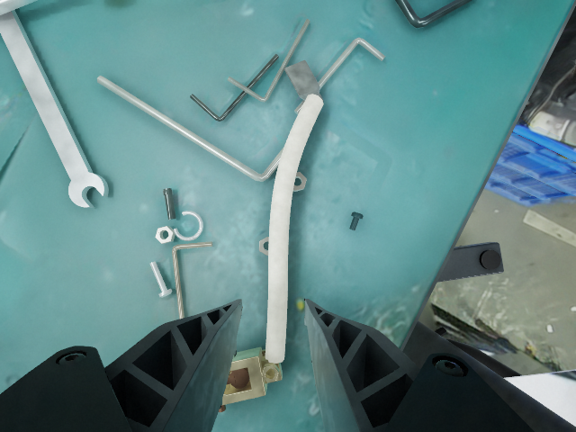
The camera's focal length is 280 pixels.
Question: Depth of the beige hex key at column 183, row 247 from the viewer?
[A] 28.9 cm
[B] 60.0 cm
[C] 13.9 cm
[D] 124.6 cm
Answer: C

Question: Guess how far the brass block at column 255, row 380 is from the lens.
[A] 6.2 cm
[B] 3.0 cm
[C] 12.6 cm
[D] 25.6 cm
Answer: C

Question: Tell me the distance from the camera to the dark grey hex key at column 403, row 5.
[A] 28.2 cm
[B] 14.6 cm
Answer: B

Question: Tell me the distance from the camera to the silver open end wrench at column 44, row 95.
[A] 8.1 cm
[B] 24.1 cm
[C] 14.0 cm
Answer: C

Question: 33 cm: is the surface at column 301, row 31 farther than that from the camera?
[A] Yes
[B] No
Answer: B

